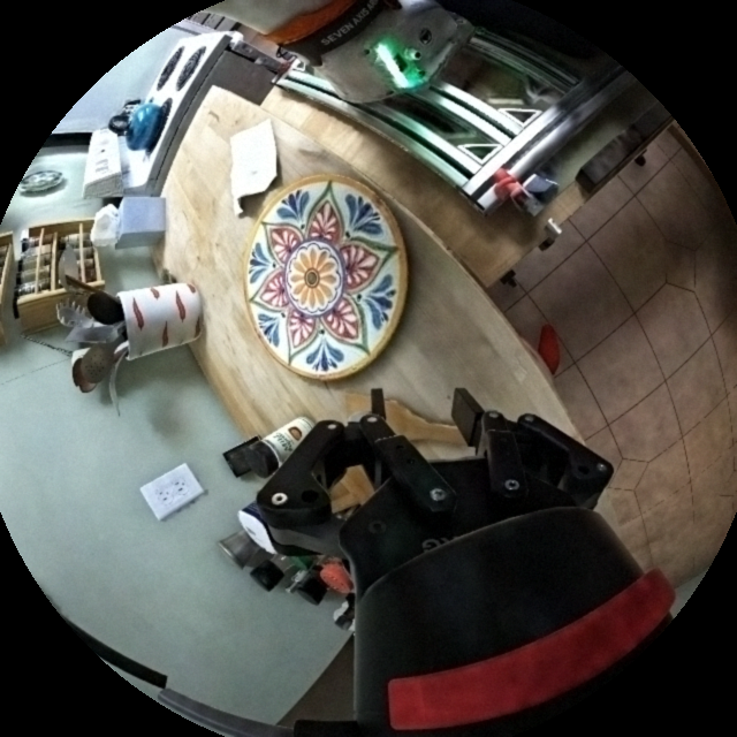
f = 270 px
Is the colourful patterned plate located at (339,274) on the left or right of the gripper as seen in the photo?
A. right B. left
Answer: B
Describe the move, relative to the hand, that would put the fingertips at the spot at (364,274).
A. right 3.4 cm, then down 8.1 cm, then forward 15.5 cm B. left 3.4 cm, then down 8.1 cm, then forward 15.5 cm C. left 3.4 cm, then up 8.1 cm, then forward 15.5 cm D. right 3.4 cm, then up 8.1 cm, then forward 15.5 cm
Answer: C
Say the move that gets the fingers lined up with the spot at (336,122).
A. right 7.8 cm, then up 35.0 cm B. right 7.8 cm, then down 35.0 cm C. left 7.8 cm, then down 35.0 cm D. left 7.8 cm, then up 35.0 cm
Answer: D
Wrist camera view: which way, up or down, to aim the gripper at the colourful patterned plate located at (339,274)?
A. up B. down
Answer: A
how far in front of the tool tip is the colourful patterned plate located at (339,274), along the approach
A. 101.1 cm B. 17.3 cm C. 31.2 cm D. 56.2 cm
Answer: B
how far till the fingertips are even with the spot at (361,116)
A. 20.4 cm B. 29.7 cm
Answer: A
What's the tool-frame vertical offset between the gripper's line and the spot at (361,116)?
A. down 32.0 cm B. up 32.0 cm
Answer: B
How far must the end effector move forward until its tips are level with the spot at (336,122)?
A. 26.5 cm B. 18.6 cm
Answer: A
